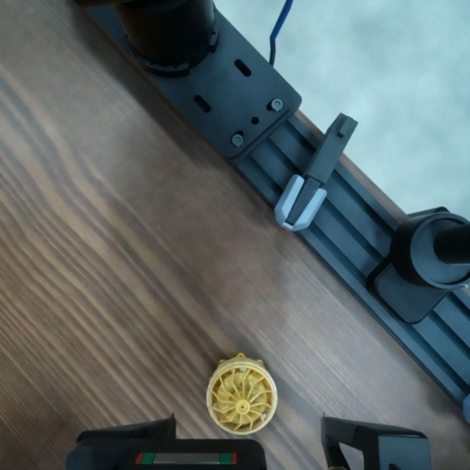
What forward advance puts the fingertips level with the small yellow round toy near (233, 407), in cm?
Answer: Around 2.9 cm to go.
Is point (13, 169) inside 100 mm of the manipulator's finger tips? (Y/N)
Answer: N
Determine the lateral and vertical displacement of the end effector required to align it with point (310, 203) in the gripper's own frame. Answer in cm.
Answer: Move 4.6 cm right and 14.1 cm up.
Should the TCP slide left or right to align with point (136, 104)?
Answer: Should be left.
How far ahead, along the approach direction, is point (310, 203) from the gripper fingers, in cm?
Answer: 2.4 cm.
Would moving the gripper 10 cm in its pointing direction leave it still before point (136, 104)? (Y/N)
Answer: N
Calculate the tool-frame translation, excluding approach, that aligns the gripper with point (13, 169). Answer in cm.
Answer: The gripper should go 18.9 cm left and 17.5 cm up.
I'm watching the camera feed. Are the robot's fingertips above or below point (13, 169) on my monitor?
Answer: In the frame, the robot's fingertips are below point (13, 169).
